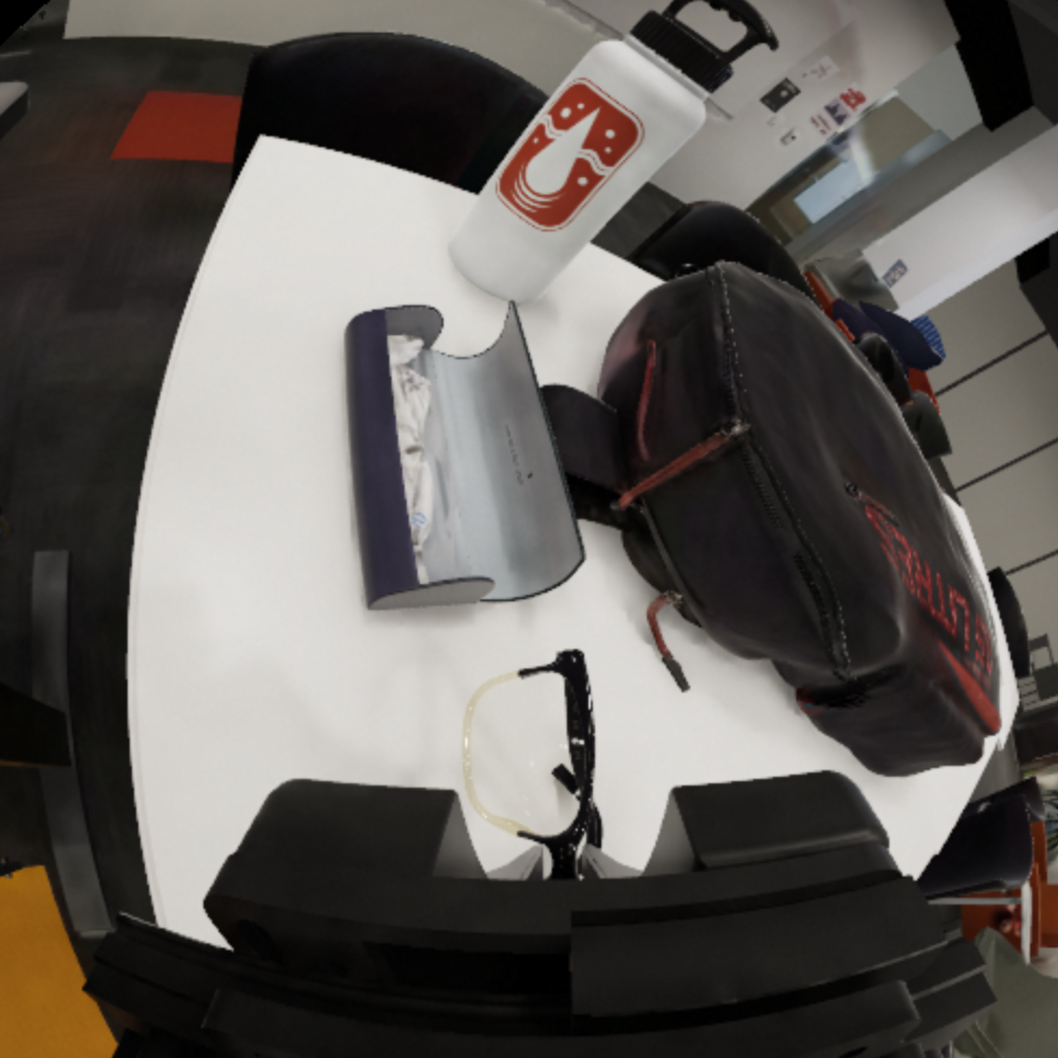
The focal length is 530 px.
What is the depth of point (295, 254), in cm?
26.9
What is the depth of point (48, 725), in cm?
45.2
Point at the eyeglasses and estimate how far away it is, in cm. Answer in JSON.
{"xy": [524, 773], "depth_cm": 15.3}
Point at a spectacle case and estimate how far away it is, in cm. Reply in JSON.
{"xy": [500, 511], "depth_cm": 28.8}
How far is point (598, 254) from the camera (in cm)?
49.4
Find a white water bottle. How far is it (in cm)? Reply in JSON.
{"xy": [596, 133], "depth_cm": 24.2}
